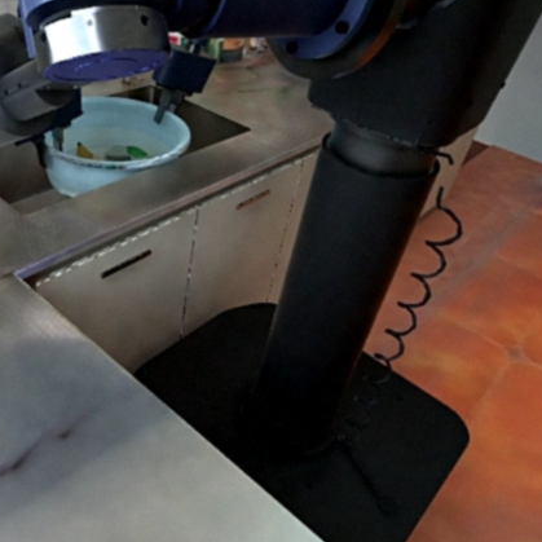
Tell me the distance from the camera to the surface at (291, 188).
about 138.0 cm

How much distance separates the camera from the surface at (336, 154)?
about 74.0 cm

Tell me how far it is between the surface at (369, 499) and the surface at (356, 271).
about 46.3 cm

